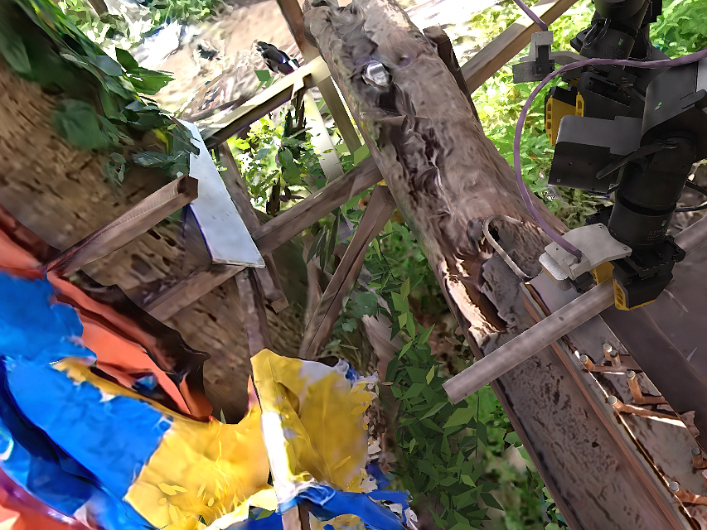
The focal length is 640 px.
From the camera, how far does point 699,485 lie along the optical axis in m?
0.613

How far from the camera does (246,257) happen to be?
1311 millimetres

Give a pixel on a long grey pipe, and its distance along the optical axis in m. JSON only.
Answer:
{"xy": [496, 361], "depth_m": 0.728}

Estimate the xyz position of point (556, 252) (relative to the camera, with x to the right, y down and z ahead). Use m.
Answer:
(0.216, -0.013, 0.679)

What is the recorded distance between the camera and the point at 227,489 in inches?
50.93

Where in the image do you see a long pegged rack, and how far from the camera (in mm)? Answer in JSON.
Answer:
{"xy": [593, 368], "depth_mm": 706}

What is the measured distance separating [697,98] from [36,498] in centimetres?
136.2

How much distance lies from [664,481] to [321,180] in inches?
70.18

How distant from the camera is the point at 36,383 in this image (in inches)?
48.88

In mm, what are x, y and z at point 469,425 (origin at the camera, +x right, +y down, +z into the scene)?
(289, 399, 1589)

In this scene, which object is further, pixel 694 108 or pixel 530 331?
pixel 530 331

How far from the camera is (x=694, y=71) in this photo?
53.5 centimetres

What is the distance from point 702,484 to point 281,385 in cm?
77.6

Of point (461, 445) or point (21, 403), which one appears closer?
point (21, 403)

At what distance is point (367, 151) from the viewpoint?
181.1cm

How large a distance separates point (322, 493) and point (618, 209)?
0.693 metres

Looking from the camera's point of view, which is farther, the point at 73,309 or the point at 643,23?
the point at 73,309

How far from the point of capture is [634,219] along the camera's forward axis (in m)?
0.642

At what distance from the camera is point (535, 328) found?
2.402ft

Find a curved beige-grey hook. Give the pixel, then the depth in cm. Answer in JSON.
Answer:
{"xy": [505, 217], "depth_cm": 93.9}
